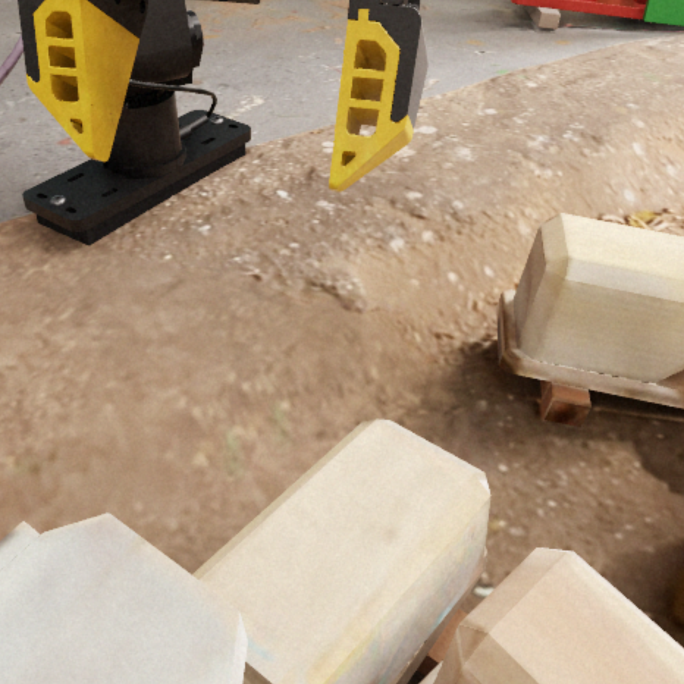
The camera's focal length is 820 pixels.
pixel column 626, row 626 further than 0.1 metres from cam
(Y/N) Y.
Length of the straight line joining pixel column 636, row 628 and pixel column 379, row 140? 0.200 metres.
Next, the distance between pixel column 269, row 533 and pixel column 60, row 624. 0.114 metres.
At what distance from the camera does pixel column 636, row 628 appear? 0.308 metres.
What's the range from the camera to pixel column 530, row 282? 0.534 metres.
